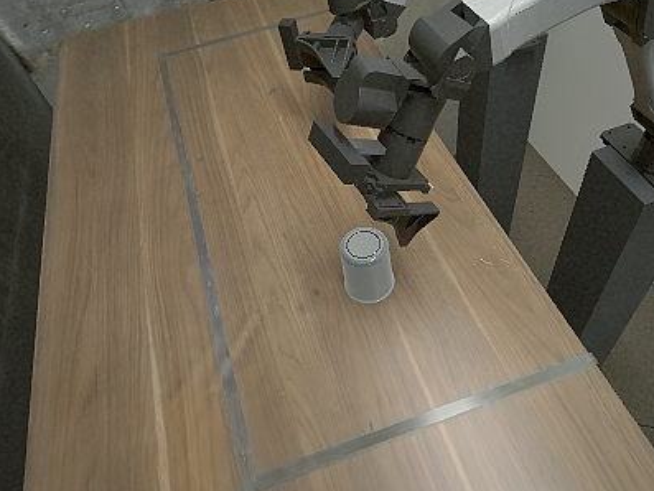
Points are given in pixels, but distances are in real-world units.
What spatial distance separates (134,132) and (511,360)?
34.13 inches

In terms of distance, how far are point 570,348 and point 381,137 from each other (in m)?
0.380

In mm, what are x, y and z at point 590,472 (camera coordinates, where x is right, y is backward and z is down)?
(305, -582, 261)

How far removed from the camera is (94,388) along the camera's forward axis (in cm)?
75.4

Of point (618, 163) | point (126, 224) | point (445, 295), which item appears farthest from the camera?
point (126, 224)

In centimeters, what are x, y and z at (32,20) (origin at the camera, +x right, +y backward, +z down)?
(-75.4, -136.7, -58.0)

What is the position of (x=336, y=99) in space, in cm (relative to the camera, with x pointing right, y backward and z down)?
(1.2, -55.6, -15.9)

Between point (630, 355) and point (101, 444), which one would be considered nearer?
point (101, 444)

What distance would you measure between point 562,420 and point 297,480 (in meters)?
0.331

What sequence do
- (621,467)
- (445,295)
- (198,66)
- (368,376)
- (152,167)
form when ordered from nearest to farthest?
1. (621,467)
2. (368,376)
3. (445,295)
4. (152,167)
5. (198,66)

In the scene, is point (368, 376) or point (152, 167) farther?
point (152, 167)

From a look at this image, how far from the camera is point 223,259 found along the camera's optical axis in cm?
85.8

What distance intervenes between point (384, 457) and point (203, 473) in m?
0.224

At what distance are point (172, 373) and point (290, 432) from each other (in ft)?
0.646

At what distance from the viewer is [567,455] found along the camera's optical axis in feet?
1.957

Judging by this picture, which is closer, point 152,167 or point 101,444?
point 101,444

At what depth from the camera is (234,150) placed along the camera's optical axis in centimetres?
102.1

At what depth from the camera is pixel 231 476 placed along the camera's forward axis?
0.649 meters

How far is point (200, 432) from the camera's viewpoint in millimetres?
689

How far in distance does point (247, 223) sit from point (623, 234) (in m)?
0.659

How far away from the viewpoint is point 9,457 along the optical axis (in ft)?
2.655

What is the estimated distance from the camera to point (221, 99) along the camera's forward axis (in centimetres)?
113.1

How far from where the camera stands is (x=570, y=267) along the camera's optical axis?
109.0 cm
